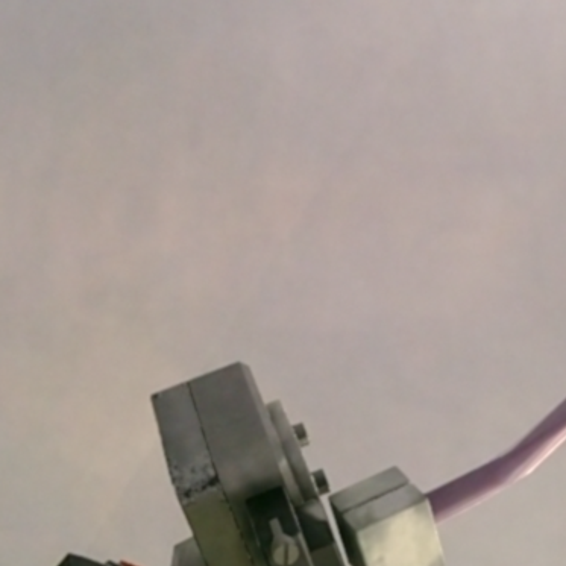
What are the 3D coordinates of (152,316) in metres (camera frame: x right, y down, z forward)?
(-0.084, 0.022, 0.878)

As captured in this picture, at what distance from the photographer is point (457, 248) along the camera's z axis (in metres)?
0.868

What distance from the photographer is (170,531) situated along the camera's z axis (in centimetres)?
89.0

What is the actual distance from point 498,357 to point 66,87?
323 mm

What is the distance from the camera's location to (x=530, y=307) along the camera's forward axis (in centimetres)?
87.0

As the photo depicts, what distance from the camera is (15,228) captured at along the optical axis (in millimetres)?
875

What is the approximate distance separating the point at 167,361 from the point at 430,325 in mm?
170

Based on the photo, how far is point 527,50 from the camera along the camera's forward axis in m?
0.856

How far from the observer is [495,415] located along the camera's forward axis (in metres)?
0.877

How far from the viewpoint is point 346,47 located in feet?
2.819

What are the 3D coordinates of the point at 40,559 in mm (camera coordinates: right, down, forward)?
(-159, 181, 893)

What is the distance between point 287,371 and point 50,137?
0.210m

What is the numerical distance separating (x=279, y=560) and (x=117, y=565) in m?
0.073

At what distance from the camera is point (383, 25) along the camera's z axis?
85.7 cm

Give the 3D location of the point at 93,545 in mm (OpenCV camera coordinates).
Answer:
(-124, 172, 892)

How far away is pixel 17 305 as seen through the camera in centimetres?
87.9
